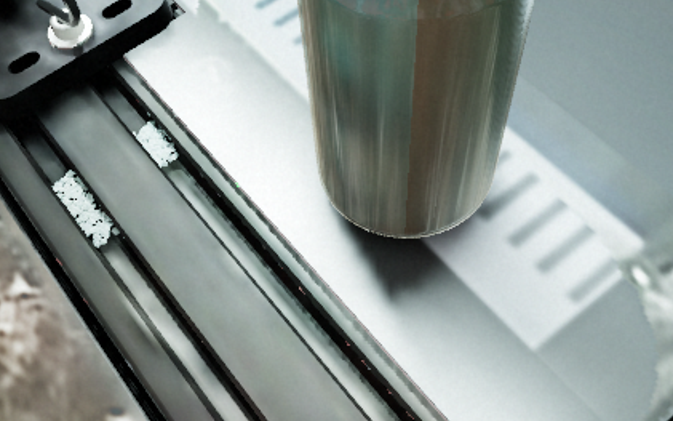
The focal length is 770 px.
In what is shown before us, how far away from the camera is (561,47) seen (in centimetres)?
24.8

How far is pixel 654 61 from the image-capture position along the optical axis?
0.798 feet

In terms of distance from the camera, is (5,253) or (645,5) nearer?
(5,253)

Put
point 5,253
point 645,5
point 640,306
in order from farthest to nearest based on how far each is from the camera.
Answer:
point 645,5
point 5,253
point 640,306

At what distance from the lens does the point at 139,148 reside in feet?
0.789

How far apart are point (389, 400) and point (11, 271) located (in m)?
0.113

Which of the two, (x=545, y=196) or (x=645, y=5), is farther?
(x=645, y=5)

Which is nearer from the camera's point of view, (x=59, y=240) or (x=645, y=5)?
(x=59, y=240)

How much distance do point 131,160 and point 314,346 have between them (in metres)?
0.082

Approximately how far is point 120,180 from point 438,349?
4.28 inches

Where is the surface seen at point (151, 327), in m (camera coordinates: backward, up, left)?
(-0.210, -0.032, 0.051)

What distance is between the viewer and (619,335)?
0.648 ft

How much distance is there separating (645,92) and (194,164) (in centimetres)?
13.9

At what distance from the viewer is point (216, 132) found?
0.778 ft

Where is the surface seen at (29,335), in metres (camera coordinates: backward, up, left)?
(-0.209, -0.034, 0.084)

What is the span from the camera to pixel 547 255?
0.690 feet

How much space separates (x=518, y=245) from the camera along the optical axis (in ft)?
0.696

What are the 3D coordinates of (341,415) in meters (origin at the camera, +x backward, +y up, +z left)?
(-0.194, -0.051, -0.001)

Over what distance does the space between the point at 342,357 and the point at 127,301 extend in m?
0.062

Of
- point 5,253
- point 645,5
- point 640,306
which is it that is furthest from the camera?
point 645,5

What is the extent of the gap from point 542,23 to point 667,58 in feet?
0.130

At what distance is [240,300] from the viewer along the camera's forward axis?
0.212 meters

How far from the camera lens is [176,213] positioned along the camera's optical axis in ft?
0.746
